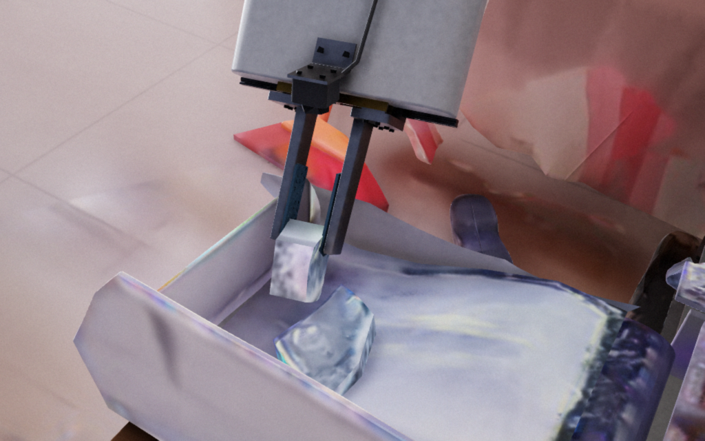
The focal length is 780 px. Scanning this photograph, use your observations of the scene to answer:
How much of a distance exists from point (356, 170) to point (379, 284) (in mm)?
98

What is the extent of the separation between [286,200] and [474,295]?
143 millimetres

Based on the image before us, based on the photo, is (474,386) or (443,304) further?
(443,304)

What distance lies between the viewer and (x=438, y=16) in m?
0.483

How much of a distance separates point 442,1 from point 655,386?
0.271 m

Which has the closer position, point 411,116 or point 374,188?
point 411,116

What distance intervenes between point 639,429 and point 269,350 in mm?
239

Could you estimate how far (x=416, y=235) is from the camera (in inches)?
22.52

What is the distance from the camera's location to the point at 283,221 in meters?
0.529

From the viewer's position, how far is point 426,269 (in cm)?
57.9

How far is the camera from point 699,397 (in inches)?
17.68

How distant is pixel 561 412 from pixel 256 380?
183 mm

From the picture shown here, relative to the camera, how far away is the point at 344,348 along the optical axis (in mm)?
504

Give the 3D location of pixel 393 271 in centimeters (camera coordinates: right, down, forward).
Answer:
(3.1, 3.8, 58.5)

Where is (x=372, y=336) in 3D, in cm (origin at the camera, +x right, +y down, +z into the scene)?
(1.4, 7.7, 52.2)

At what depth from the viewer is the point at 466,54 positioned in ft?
1.613

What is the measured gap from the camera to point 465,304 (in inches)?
20.82

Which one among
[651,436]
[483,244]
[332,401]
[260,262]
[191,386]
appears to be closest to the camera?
[332,401]

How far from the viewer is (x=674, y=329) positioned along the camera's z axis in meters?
1.074

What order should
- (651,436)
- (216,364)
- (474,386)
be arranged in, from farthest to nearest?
(651,436), (474,386), (216,364)

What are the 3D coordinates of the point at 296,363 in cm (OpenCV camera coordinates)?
(-3.6, 9.1, 49.8)

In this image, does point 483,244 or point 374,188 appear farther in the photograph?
point 374,188

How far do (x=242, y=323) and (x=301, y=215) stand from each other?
9.5 centimetres
